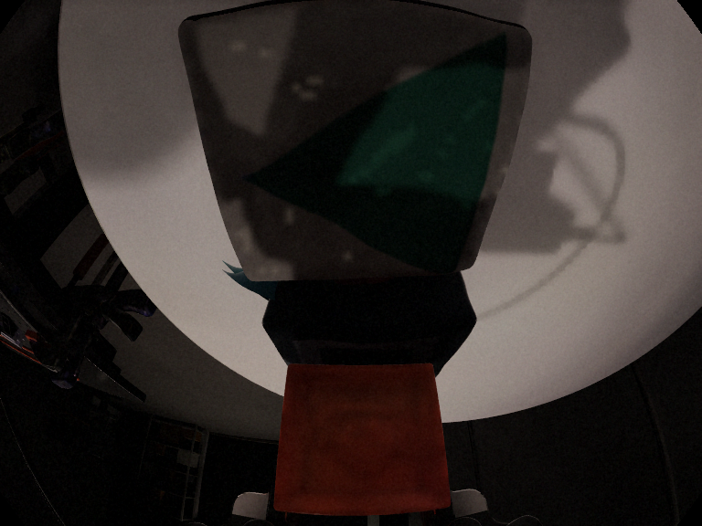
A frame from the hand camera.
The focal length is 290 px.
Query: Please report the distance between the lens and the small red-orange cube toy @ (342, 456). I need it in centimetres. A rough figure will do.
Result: 8
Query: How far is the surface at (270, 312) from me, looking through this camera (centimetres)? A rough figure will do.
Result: 10
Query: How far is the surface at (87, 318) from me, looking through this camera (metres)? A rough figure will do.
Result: 0.25
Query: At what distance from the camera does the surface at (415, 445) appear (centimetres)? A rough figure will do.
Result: 8
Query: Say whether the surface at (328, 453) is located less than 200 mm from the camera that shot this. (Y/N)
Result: Y.
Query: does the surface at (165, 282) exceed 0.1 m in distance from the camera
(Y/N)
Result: Y.
